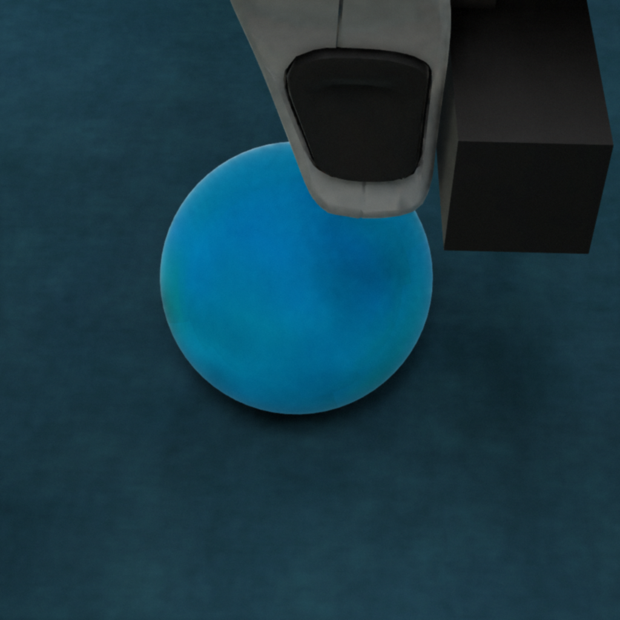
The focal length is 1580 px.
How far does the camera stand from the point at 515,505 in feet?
1.201

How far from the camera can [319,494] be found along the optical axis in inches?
14.55

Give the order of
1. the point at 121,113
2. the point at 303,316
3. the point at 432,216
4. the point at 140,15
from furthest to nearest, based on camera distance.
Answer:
1. the point at 140,15
2. the point at 121,113
3. the point at 432,216
4. the point at 303,316

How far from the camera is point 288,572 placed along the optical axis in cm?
35.4

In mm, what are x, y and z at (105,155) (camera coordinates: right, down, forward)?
(-59, -45, 457)

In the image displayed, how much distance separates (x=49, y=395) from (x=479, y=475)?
10.8 centimetres

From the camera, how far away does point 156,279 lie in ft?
1.381

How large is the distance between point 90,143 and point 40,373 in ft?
0.297

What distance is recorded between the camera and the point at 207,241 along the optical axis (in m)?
0.352

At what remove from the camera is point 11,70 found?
486 mm

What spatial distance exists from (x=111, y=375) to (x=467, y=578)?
0.106 meters

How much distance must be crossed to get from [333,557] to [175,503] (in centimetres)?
4.0

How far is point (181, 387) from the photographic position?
394 millimetres

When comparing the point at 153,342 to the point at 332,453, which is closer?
the point at 332,453

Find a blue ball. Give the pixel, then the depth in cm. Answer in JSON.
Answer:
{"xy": [330, 295], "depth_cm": 34.6}

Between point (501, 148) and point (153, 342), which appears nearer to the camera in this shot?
point (501, 148)

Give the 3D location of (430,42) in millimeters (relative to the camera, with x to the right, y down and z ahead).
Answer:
(19, -43, 251)

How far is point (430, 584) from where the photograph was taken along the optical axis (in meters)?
0.351
